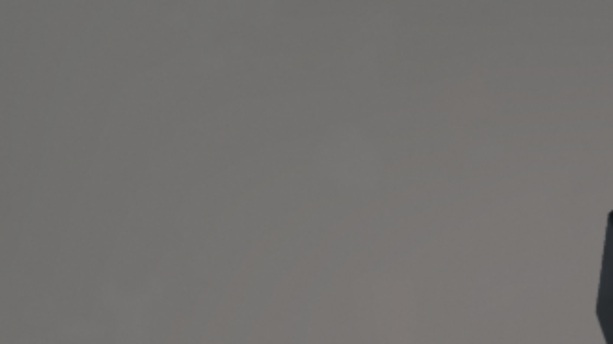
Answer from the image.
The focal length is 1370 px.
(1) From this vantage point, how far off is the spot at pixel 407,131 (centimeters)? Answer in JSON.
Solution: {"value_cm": 198.9}
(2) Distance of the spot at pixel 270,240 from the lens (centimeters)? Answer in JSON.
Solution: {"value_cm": 208.8}
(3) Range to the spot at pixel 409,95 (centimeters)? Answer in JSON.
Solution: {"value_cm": 196.0}
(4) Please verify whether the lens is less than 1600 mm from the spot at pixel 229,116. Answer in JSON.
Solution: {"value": false}
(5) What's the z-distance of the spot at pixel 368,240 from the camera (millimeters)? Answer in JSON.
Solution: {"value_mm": 2084}
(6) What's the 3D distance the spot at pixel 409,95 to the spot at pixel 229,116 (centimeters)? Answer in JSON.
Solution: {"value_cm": 26.2}
